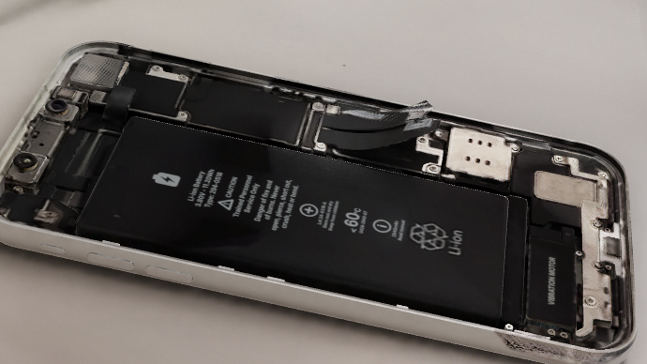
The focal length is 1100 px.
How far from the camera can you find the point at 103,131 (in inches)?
10.81

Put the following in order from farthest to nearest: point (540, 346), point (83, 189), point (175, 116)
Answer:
point (175, 116), point (83, 189), point (540, 346)

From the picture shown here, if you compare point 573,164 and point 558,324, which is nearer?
point 558,324

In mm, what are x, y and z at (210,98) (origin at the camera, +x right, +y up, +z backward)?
(-29, 22, -287)

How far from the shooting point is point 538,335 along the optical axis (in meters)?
0.238

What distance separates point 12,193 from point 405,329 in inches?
3.70

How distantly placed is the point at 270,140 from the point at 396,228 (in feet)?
0.137

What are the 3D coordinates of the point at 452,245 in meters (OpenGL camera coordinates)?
(0.030, -0.015, -0.256)

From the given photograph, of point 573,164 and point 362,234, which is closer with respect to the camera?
point 362,234

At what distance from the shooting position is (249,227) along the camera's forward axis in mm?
251

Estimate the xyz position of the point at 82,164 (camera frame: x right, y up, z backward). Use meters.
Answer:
(-0.058, 0.004, -0.266)

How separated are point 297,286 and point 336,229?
0.90 inches

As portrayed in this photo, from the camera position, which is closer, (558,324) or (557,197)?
(558,324)

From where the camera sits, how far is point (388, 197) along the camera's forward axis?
26.6 centimetres

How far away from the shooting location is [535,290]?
249 mm

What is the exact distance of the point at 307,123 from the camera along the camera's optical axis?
0.285m

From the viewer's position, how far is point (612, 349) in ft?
0.773

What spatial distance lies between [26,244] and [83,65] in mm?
65

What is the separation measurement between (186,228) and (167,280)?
0.013 meters

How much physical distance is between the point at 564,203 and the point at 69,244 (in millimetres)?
120

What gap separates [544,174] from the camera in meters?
0.281

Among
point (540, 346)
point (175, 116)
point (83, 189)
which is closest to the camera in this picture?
point (540, 346)

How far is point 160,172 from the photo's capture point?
0.262 m
